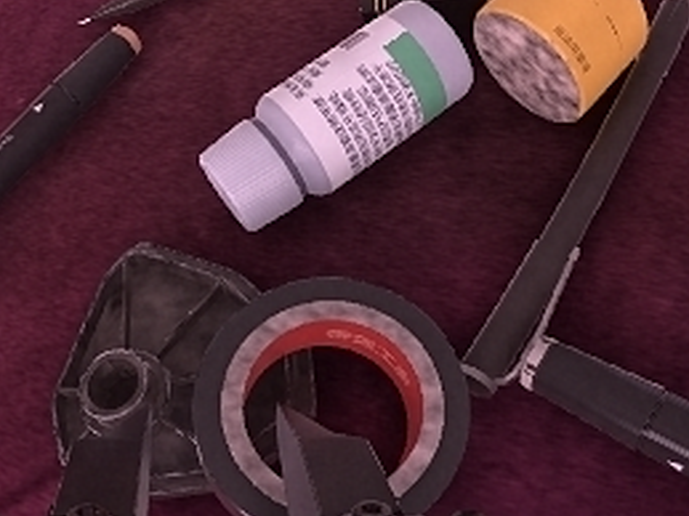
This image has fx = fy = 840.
Find the real distance, not the image one, between the white bottle @ 395,89 and the surface at 554,227. Round it.
Answer: I get 0.06 m.
Find the real distance, not the image one, between the surface at 371,144 and the surface at 46,126. Round it.
Answer: I get 0.12 m.
Find the real distance, not the image one, between the surface at 586,379 and the surface at 158,347. Round it.
Answer: I get 0.11 m.
Find the real distance, not the image one, between the surface at 312,299 and the surface at 277,325. Round it.
Answer: I get 0.01 m.
When you look at this picture and think about how far things are from the camera, which would you say is nearer, the white bottle @ 395,89 or the surface at 277,325?
Answer: Going with the surface at 277,325.
Of the two, the surface at 312,299 and the surface at 46,126, which is closest to the camera?
Answer: The surface at 312,299 is the nearer one.
Which of the surface at 586,379 or the surface at 158,347 is the shorter distance from the camera?
Answer: The nearer one is the surface at 586,379.
